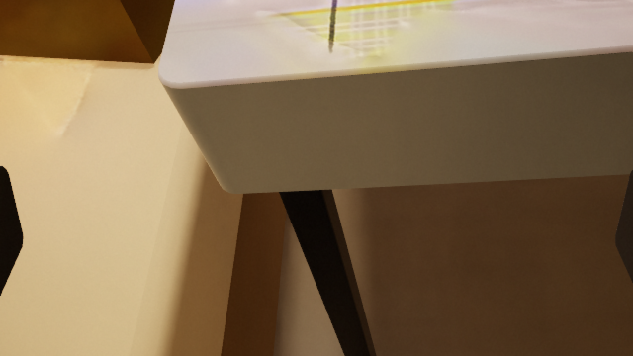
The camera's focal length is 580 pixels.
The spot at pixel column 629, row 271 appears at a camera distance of 93 mm.
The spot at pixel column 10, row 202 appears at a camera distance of 93 mm.
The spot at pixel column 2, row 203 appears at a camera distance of 91 mm.
